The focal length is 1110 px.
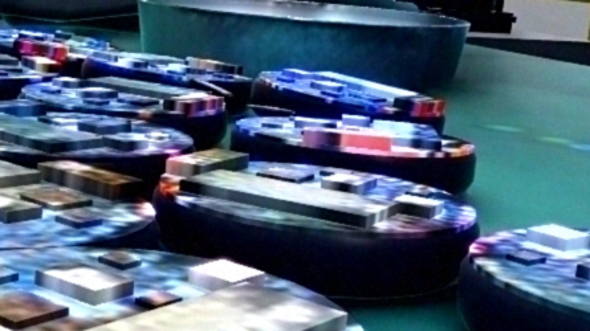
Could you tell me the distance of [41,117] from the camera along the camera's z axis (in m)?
0.196

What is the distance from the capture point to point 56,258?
11.4 centimetres

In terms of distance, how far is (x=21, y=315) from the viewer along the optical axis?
0.307ft

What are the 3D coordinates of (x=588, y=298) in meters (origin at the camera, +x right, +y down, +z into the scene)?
(0.030, 0.014, 0.120)

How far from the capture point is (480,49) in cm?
58.7

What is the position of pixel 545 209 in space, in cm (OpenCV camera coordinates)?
(4.5, 0.8, 21.1)

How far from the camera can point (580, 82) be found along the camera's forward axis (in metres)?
0.456

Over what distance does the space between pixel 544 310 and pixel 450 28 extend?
0.269m

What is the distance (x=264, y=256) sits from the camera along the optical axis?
5.42 inches

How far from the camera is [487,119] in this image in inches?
12.80

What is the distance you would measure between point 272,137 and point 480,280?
0.248 feet

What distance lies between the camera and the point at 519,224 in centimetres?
19.6

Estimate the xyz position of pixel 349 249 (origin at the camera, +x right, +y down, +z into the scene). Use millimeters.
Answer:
(7, 10, 137)

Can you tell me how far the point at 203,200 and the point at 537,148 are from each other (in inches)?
6.00

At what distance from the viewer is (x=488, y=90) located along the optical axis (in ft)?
1.313
